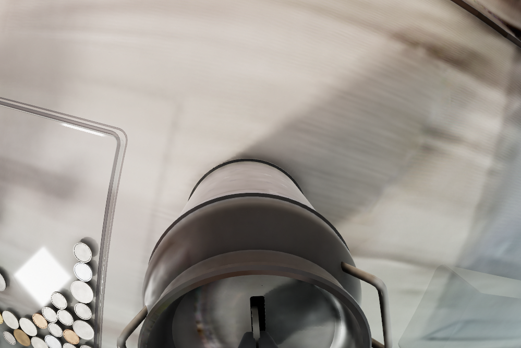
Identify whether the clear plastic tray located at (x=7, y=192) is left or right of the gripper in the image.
Left

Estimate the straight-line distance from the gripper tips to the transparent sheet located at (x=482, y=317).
23.7 centimetres

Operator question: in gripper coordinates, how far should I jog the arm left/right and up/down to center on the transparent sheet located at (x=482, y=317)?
Right by 20.1 centimetres, down by 9.5 centimetres

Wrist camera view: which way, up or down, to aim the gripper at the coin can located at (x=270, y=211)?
Up

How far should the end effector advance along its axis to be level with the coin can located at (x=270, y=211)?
2.6 centimetres

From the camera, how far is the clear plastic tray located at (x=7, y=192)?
23.0 centimetres

